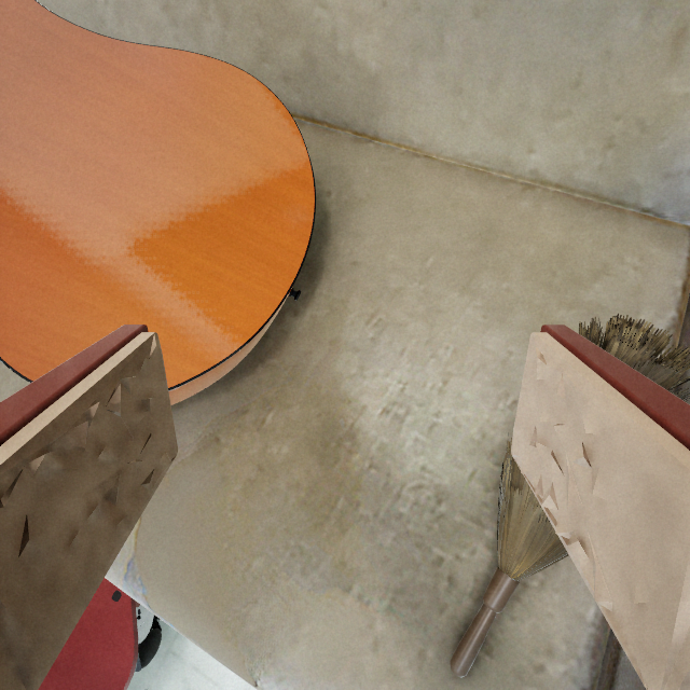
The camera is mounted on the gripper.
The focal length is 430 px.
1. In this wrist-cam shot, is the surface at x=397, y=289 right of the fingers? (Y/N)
Y
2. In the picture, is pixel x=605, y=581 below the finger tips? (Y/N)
Y
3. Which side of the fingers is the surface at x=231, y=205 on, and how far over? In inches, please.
left: 4.3
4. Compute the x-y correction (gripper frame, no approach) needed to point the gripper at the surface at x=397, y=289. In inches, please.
right: 2.3, down: 3.8
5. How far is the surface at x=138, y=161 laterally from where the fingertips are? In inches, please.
left: 7.3
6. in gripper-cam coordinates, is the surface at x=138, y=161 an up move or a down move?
up
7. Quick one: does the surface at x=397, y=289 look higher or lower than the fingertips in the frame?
higher
